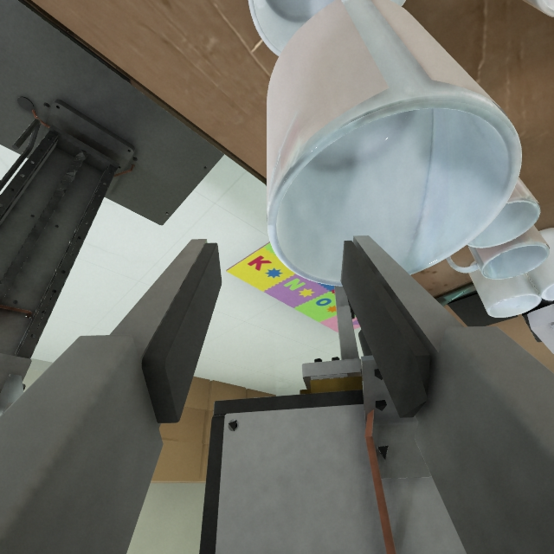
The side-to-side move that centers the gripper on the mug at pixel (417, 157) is 7.3cm right.
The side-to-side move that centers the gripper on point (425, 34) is 5.4cm right.
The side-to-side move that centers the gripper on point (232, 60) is 4.2cm left.
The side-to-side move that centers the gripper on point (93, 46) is 17.5cm left.
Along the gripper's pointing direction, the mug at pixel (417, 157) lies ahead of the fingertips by 9.1cm.
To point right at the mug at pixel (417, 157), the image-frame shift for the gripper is up.
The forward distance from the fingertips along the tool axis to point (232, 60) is 30.1cm.
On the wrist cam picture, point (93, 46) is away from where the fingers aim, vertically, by 10.1cm up.
